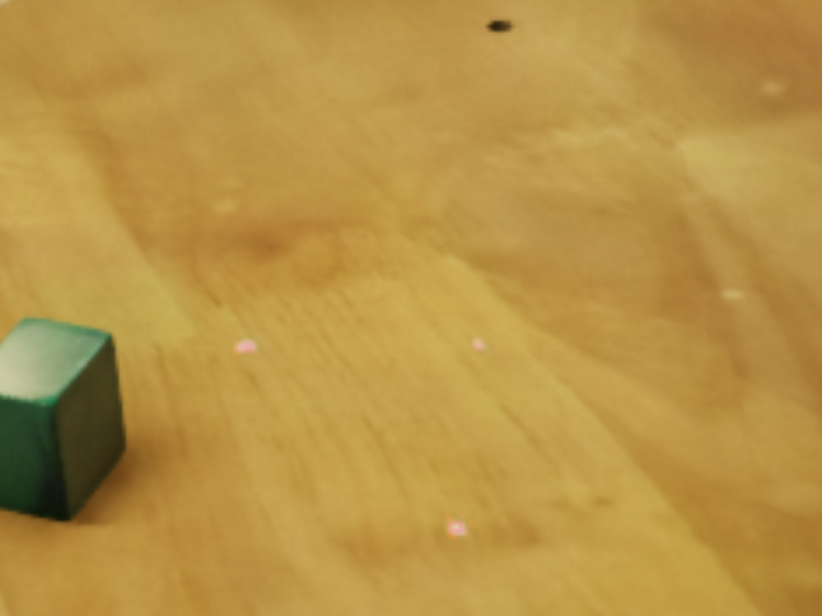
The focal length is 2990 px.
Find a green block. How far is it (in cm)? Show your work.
Location: (40, 439)
Edge pixels: (45, 318), (45, 518)
Size in pixels = 518 - 318 = 200 px
True size ~ 4.7 cm
Depth = focal length * true size / size in pixels = 2990 * 4.7 / 200 = 70.3 cm
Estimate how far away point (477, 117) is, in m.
0.859
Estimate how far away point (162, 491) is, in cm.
70.1
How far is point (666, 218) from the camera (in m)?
0.803
